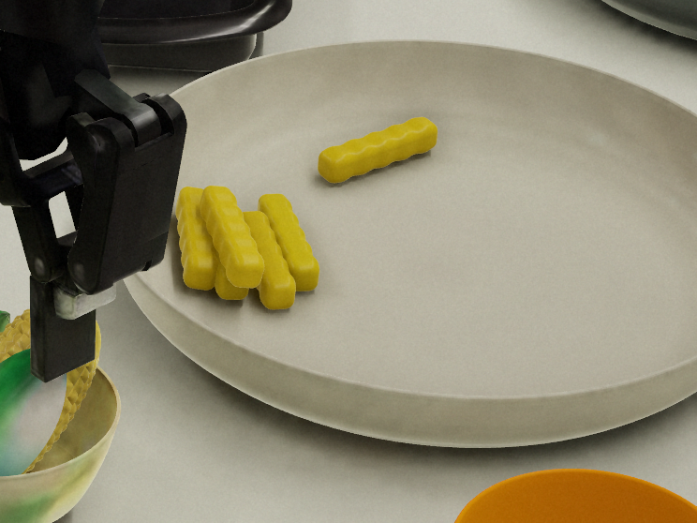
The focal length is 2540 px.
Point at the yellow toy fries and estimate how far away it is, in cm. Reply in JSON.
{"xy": [196, 238], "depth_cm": 93.4}
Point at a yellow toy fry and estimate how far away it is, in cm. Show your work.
Position in the image: (377, 149)
Edges: (371, 132), (383, 166)
Span in pixels = √((383 - 371)² + (166 - 132)²) = 36 px
Physical span ≈ 1.4 cm
Distance from the camera = focal length × physical span / span in pixels = 2540 × 1.4 / 36 = 98.8 cm
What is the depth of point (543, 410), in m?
0.828
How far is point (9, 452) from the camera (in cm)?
79.0
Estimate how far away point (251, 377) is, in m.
0.848
